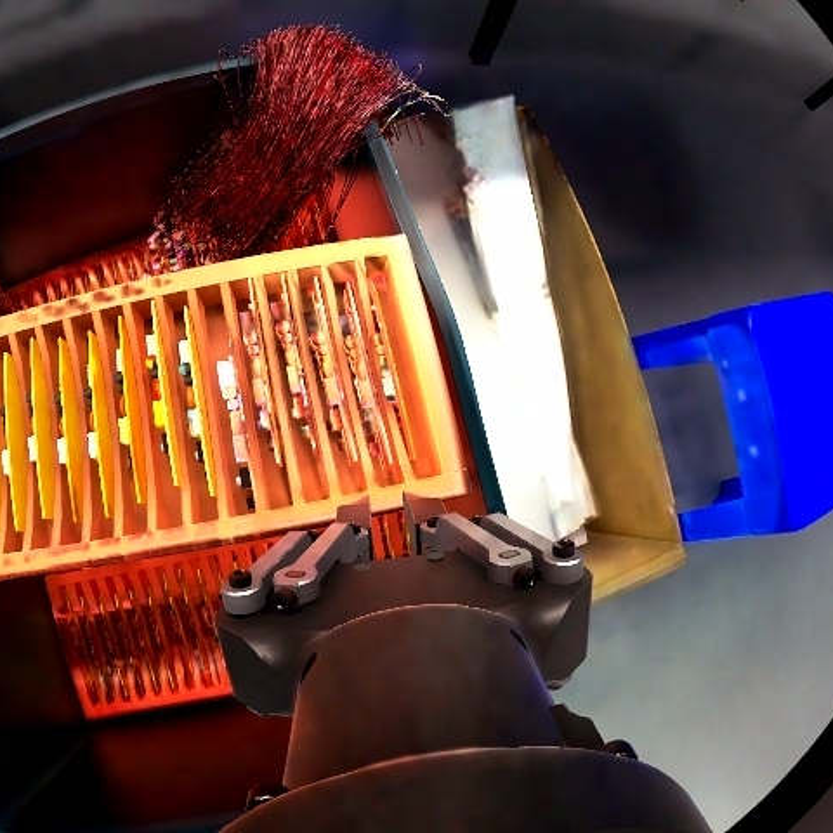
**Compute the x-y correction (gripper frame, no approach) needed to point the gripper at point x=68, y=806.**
232 mm left; 262 mm down.

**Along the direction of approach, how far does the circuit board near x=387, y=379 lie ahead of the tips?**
~57 mm.

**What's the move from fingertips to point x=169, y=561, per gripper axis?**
187 mm left; 129 mm down; 202 mm forward.

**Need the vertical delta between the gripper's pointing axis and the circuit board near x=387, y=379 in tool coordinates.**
49 mm up.

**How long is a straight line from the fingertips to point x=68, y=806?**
~350 mm.

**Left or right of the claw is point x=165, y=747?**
Left.

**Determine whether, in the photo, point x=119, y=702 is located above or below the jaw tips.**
Below.

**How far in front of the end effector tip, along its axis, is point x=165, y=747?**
~104 mm.

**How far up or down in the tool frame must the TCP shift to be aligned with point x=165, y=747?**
271 mm down.

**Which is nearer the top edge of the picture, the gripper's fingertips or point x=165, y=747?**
The gripper's fingertips.

